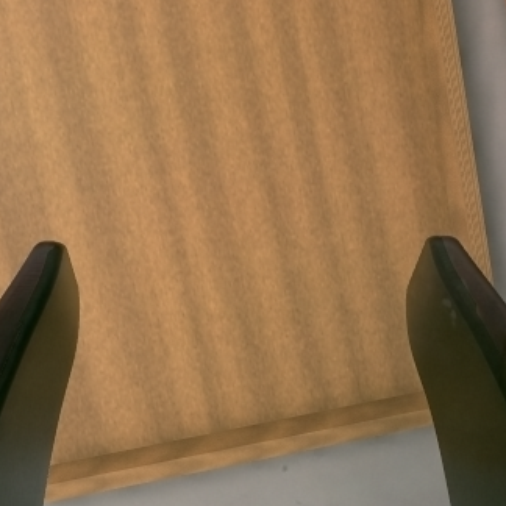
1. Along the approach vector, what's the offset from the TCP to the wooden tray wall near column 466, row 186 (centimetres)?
11.4 centimetres
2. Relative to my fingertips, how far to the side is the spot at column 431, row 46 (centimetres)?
9.1 centimetres right
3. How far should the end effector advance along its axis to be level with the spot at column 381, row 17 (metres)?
0.176 metres
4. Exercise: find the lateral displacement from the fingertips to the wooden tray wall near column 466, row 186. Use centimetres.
10.6 centimetres right
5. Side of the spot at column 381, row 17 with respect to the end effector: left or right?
right
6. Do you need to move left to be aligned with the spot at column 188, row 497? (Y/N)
Y
